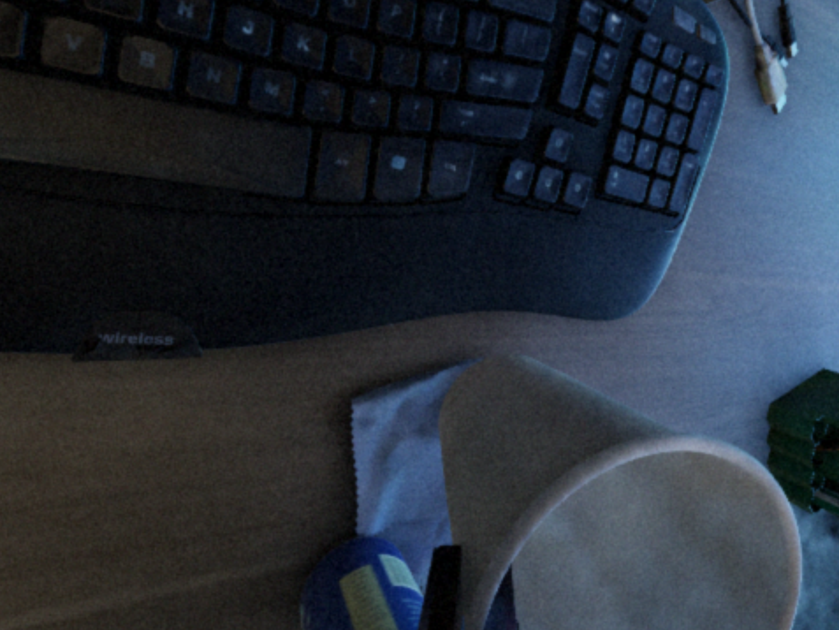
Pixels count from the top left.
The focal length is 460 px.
> Teleop check: in the wrist view, should I jog up or down to line up with the cable at (767, 78), and how far? Round it.
20 cm up.
> left/right distance from the fingertips to the cable at (767, 78)
Round it.
24 cm right.
> How far is the cable at (767, 78) beyond where the jaws currently end, along the gripper axis? Round it.
About 29 cm.
